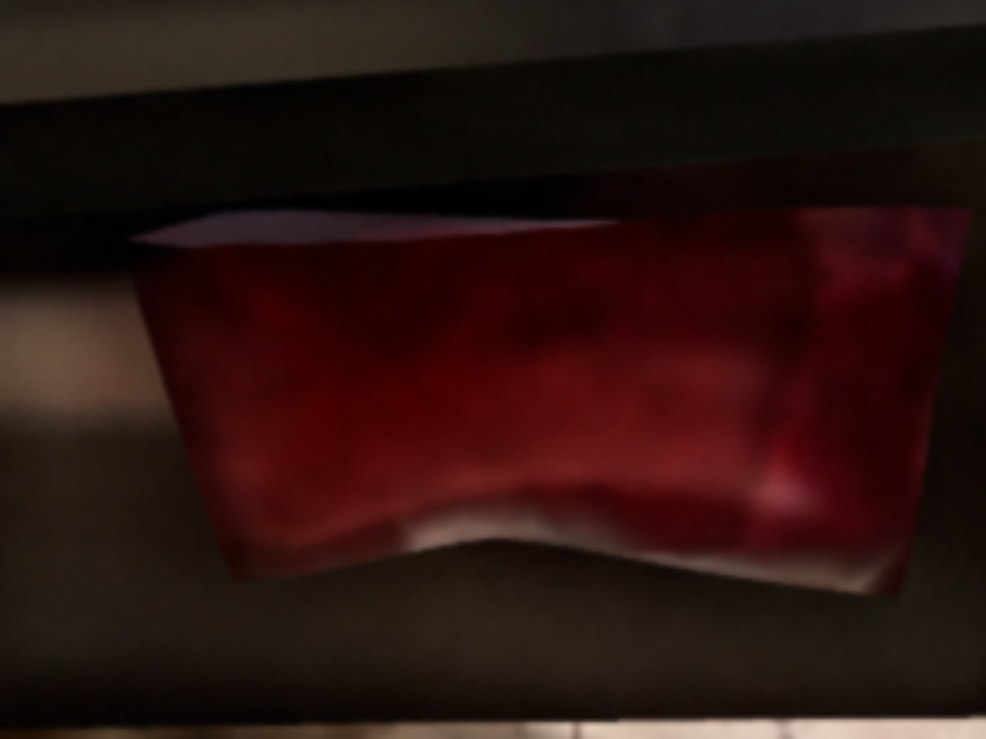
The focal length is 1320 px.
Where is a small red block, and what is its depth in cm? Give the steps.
Location: (315, 386)
Endpoints: (170, 402), (935, 402)
Span in the image = 935 − 170 = 765 px
Physical span ≈ 4.5 cm
Distance from the camera = focal length × physical span ÷ span in the image = 1320 × 4.5 ÷ 765 = 7.8 cm
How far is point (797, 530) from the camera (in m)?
0.085
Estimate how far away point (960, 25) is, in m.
0.052
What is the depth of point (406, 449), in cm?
8.0
